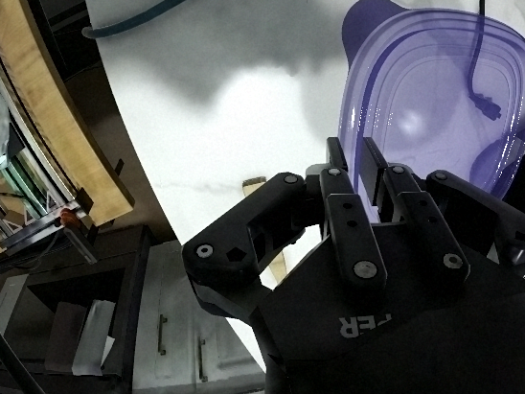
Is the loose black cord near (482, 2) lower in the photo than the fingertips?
no
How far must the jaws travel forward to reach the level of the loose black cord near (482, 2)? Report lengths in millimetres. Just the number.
146
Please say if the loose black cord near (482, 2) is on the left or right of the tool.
right
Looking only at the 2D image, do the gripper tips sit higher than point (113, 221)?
yes
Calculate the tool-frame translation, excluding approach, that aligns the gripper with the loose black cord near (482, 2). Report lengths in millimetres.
168 to the right, 107 up
